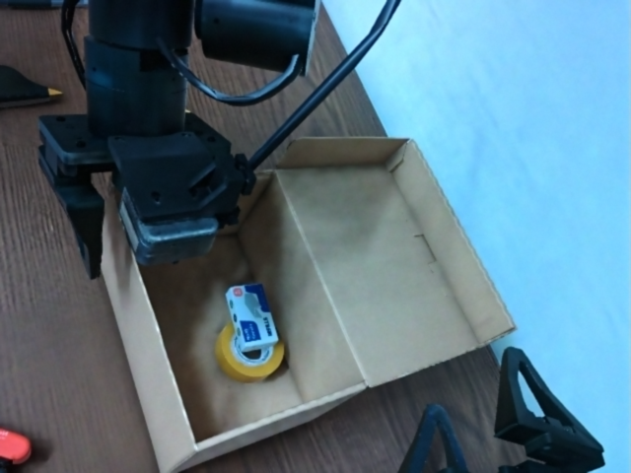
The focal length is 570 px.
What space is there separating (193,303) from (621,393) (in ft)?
1.26

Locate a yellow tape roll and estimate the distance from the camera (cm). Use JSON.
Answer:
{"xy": [273, 359], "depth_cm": 48.0}

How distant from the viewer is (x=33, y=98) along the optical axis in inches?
20.32

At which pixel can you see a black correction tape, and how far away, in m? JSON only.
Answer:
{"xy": [27, 90], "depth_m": 0.513}

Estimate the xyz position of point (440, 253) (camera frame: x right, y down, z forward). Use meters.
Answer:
(0.113, 0.016, 0.517)

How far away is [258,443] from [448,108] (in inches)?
15.94

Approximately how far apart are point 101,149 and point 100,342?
0.19 meters

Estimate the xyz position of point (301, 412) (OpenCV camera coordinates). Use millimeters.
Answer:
(-10, 118, 383)

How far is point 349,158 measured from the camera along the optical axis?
1.705 ft

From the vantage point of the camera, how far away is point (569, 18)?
50.6cm

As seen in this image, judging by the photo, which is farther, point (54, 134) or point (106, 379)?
point (106, 379)

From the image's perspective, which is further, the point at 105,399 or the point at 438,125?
the point at 438,125

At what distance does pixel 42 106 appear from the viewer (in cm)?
52.8

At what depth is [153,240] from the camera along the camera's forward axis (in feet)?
0.94

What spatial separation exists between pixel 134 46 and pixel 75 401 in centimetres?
26.2

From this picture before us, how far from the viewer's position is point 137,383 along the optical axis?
1.424ft

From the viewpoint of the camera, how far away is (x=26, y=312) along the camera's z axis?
1.424ft

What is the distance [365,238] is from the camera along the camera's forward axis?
49.1 cm

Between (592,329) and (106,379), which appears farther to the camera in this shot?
(592,329)
